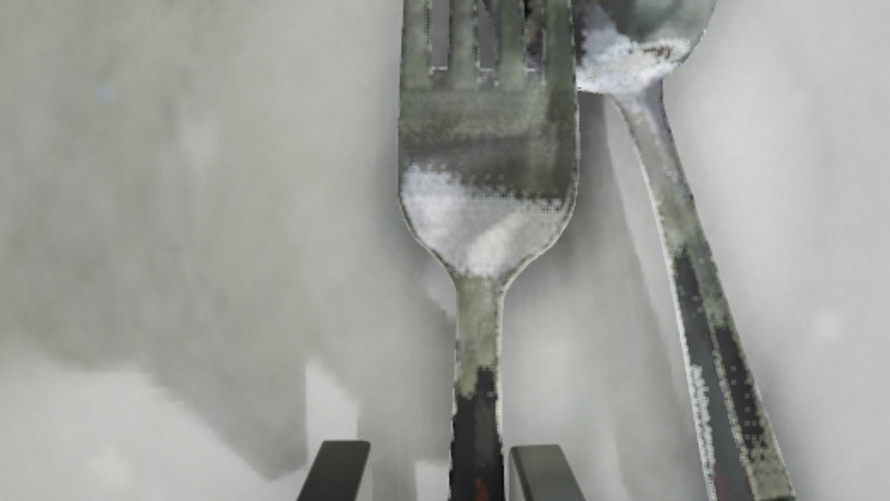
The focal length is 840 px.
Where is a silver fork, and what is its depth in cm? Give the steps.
Position in the image: (455, 151)
Edge pixels: (396, 191), (576, 191)
Span in the image = 576 - 396 = 180 px
Real span ~ 2.6 cm
Distance = focal length * real span / span in the image = 840 * 2.6 / 180 = 12.1 cm
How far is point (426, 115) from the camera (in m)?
0.13
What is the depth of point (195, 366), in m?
0.13
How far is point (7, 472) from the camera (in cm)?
12.0
